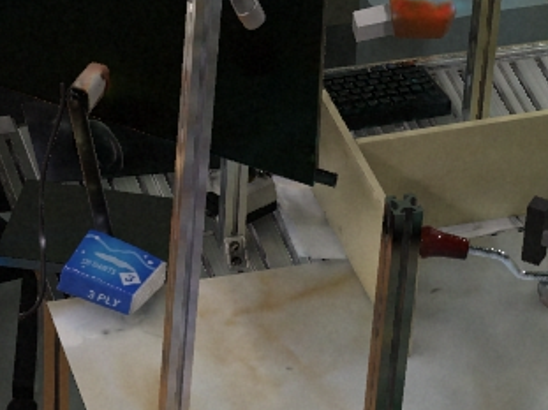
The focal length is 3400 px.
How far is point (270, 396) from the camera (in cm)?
437.4
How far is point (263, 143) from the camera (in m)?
4.413
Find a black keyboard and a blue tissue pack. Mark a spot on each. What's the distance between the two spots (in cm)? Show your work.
Black keyboard: at (367, 90), depth ≈ 486.5 cm
Blue tissue pack: at (92, 273), depth ≈ 449.1 cm
Gap across the image ≈ 48.0 cm
Depth gap = 486.5 - 449.1 = 37.4 cm
Total distance = sqrt(gap across the image^2 + depth gap^2) = sqrt(48.0^2 + 37.4^2) = 60.9 cm
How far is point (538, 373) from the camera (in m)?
4.407
